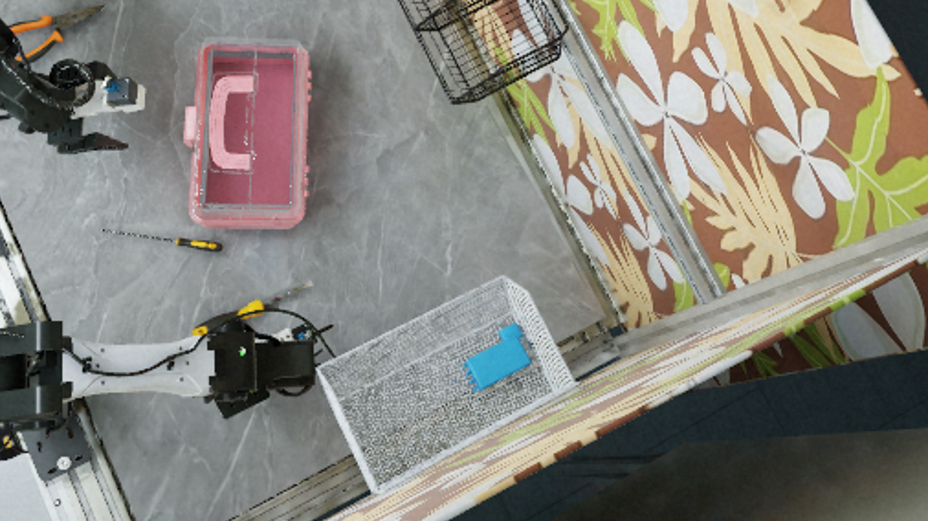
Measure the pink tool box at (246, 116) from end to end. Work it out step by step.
Real size ≈ 26.5 cm
Edge pixels: (244, 229), (249, 38)
Apparent size = √((249 − 244)² + (229 − 38)²) = 191 px
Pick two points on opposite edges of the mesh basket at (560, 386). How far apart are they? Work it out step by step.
Real size ≈ 27.0 cm
Edge pixels: (342, 433), (550, 330)
Apparent size = √((550 − 342)² + (433 − 330)²) = 232 px
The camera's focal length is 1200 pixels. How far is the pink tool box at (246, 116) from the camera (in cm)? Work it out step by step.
Depth = focal length × real size / apparent size = 1200 × 26.5 / 191 = 166.5 cm
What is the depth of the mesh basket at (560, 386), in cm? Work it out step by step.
Depth = focal length × real size / apparent size = 1200 × 27.0 / 232 = 139.7 cm
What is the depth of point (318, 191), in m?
1.766
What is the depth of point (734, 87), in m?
1.189
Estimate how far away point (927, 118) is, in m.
0.925
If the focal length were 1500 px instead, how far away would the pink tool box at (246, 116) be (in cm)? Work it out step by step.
Depth = focal length × real size / apparent size = 1500 × 26.5 / 191 = 208.1 cm
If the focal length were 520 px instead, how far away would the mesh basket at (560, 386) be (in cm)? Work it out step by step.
Depth = focal length × real size / apparent size = 520 × 27.0 / 232 = 60.5 cm
